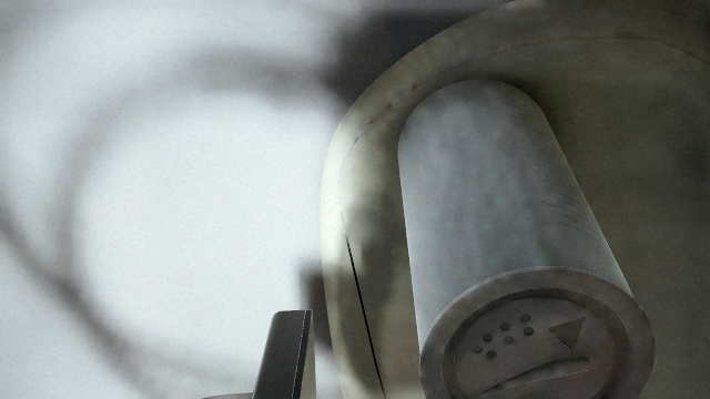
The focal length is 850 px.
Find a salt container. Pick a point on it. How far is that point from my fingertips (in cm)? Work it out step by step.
Where the fingertips would meet: at (530, 321), depth ≈ 17.0 cm
Salt container: at (519, 254), depth ≈ 14.8 cm
Ahead = object depth − fingertip depth = 14.8 − 17.0 = -2.2 cm
Right of the fingertips ≈ -0.7 cm
Down from the fingertips ≈ -1.5 cm
Straight-line distance = √(ahead² + right² + down²) = √((-2.2)² + (-0.7)² + (-1.5)²) = 2.8 cm
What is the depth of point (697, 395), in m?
0.271
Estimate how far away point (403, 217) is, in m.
0.239
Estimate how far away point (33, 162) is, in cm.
23.6
